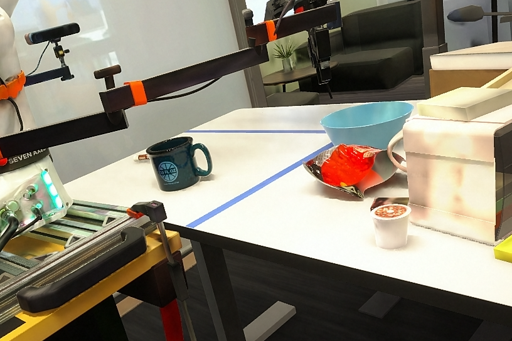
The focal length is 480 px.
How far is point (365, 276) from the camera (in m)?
0.578
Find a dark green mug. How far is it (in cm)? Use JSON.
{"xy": [178, 155], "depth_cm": 99.5}
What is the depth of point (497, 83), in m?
0.667
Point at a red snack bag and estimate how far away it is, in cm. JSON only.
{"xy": [365, 166], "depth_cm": 72.8}
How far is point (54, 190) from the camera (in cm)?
89.4
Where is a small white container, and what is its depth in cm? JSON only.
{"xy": [386, 230], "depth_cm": 58.9}
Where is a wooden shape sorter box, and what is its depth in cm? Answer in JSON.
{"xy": [497, 81], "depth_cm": 66.6}
